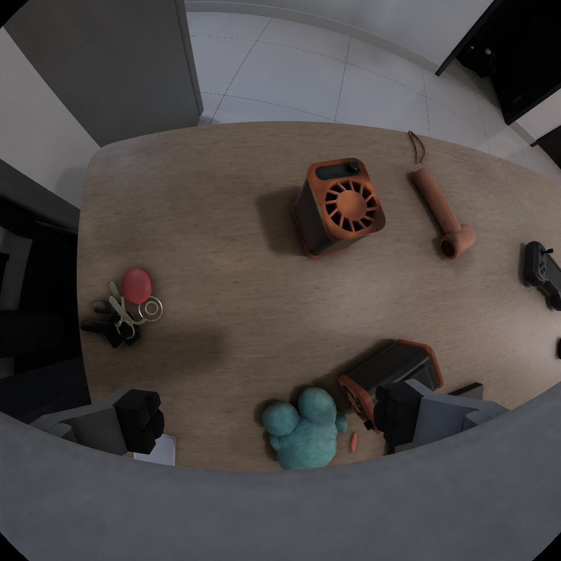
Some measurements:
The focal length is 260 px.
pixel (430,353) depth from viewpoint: 22.7 centimetres
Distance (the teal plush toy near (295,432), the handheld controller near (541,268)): 50.3 centimetres
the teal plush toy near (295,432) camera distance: 24.5 centimetres
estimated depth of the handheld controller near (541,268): 30.4 centimetres
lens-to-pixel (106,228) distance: 27.3 centimetres
